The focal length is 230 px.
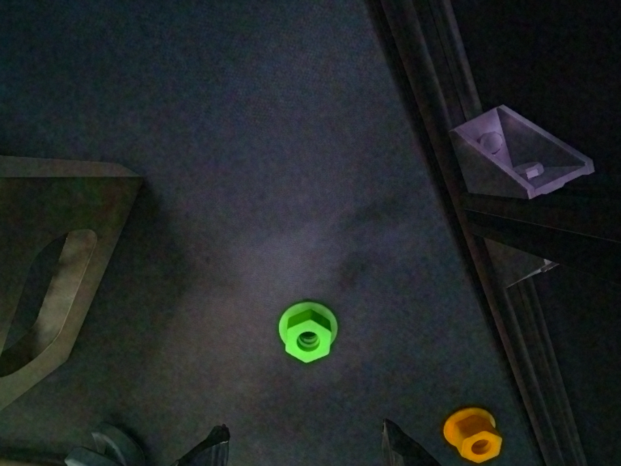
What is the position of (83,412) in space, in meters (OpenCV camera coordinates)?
(-0.149, 0.117, 0.150)

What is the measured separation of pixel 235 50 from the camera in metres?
0.10

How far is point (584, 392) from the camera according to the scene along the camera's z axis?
12.9 centimetres

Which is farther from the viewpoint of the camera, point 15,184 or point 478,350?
point 478,350

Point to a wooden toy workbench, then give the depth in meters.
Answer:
(100, 206), 0.098 meters

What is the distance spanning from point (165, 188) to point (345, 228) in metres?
0.10

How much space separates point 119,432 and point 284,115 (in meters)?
0.22

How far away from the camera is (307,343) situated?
130 millimetres

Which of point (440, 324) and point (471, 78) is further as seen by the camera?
point (440, 324)

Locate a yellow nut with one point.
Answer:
[473, 423]

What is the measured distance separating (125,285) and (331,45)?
163mm

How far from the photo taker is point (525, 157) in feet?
0.28

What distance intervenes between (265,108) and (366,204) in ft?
0.22

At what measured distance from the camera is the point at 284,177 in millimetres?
115

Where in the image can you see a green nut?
(322,315)

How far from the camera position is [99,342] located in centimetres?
13.7

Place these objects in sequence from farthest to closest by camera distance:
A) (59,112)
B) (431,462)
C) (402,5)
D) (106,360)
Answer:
(106,360) → (59,112) → (402,5) → (431,462)

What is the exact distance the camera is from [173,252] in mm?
124

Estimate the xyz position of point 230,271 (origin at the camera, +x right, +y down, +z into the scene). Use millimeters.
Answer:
(-44, 21, 127)

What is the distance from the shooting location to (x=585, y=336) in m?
0.11
